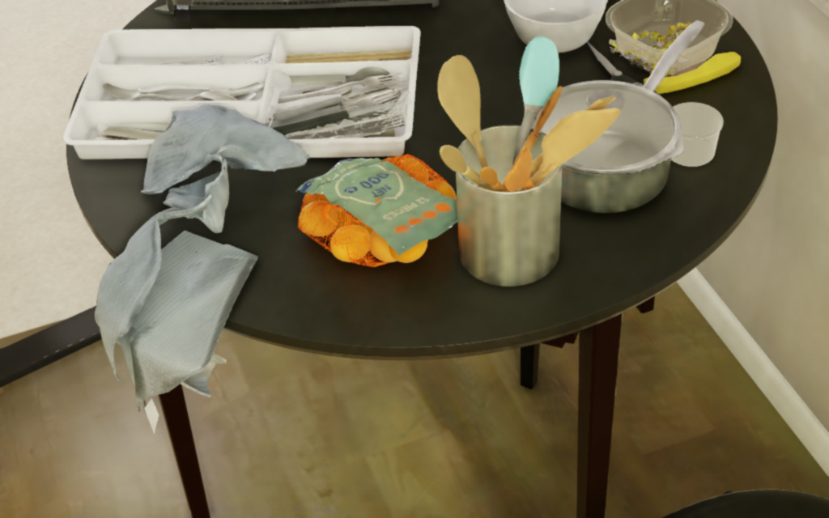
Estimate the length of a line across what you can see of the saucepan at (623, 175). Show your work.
Actual size ~ 17.4 cm
Edges: (562, 202), (683, 149)
Size in pixels = sqrt((683 - 562)**2 + (202 - 149)**2) = 132 px
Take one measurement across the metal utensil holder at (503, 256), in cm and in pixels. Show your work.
Actual size ~ 12.9 cm
Edges: (458, 228), (560, 224)
Size in pixels = sqrt((560 - 458)**2 + (228 - 224)**2) = 102 px
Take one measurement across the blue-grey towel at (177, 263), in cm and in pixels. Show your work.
Actual size ~ 16.5 cm
Edges: (127, 244), (241, 289)
Size in pixels = sqrt((241 - 127)**2 + (289 - 244)**2) = 123 px
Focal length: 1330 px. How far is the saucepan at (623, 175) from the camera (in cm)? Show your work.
Depth = focal length * actual size / size in pixels = 1330 * 17.4 / 132 = 175.3 cm
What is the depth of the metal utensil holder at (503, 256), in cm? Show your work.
Depth = focal length * actual size / size in pixels = 1330 * 12.9 / 102 = 168.2 cm
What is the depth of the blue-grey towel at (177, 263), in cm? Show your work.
Depth = focal length * actual size / size in pixels = 1330 * 16.5 / 123 = 178.4 cm
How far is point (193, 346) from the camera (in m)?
1.660
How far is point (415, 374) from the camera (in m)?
2.585
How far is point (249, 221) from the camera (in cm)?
182.3
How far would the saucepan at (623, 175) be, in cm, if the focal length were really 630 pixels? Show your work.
Depth = focal length * actual size / size in pixels = 630 * 17.4 / 132 = 83.0 cm
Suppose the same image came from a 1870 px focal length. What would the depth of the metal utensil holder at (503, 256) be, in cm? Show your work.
Depth = focal length * actual size / size in pixels = 1870 * 12.9 / 102 = 236.5 cm
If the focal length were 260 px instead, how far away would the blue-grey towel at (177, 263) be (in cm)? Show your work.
Depth = focal length * actual size / size in pixels = 260 * 16.5 / 123 = 34.9 cm
